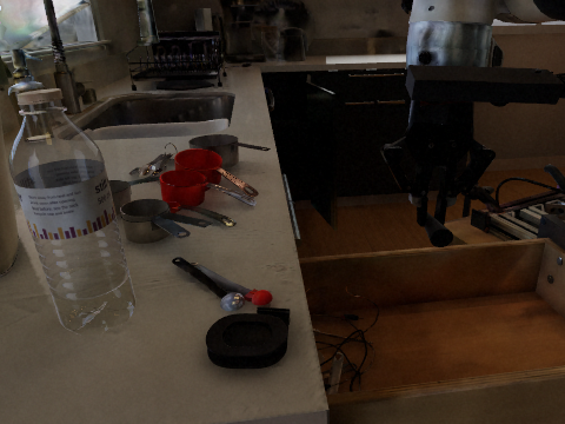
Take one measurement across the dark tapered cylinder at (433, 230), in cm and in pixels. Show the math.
Physical span ≈ 3.6 cm
Opposite edges: (425, 223), (448, 243)
Span in pixels = √((448 - 425)² + (243 - 223)²) = 30 px
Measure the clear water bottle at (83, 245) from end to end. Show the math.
Physical span ≈ 18.7 cm
Opposite edges: (36, 103), (111, 330)
Span in pixels = √((111 - 36)² + (330 - 103)²) = 239 px
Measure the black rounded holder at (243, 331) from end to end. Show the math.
Physical span ≈ 6.4 cm
Opposite edges: (206, 338), (288, 338)
Span in pixels = 288 - 206 = 82 px
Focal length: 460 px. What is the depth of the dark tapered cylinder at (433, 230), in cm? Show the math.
Distance = focal length · physical span / span in pixels = 460 · 3.6 / 30 = 55.2 cm
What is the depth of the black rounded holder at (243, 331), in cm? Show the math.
Distance = focal length · physical span / span in pixels = 460 · 6.4 / 82 = 35.9 cm
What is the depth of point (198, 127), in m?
1.341
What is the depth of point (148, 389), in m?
0.329
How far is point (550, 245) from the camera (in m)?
0.668
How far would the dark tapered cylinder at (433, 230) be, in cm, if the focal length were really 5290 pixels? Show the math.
Distance = focal length · physical span / span in pixels = 5290 · 3.6 / 30 = 634.8 cm
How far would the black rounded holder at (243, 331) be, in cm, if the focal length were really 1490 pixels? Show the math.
Distance = focal length · physical span / span in pixels = 1490 · 6.4 / 82 = 116.3 cm
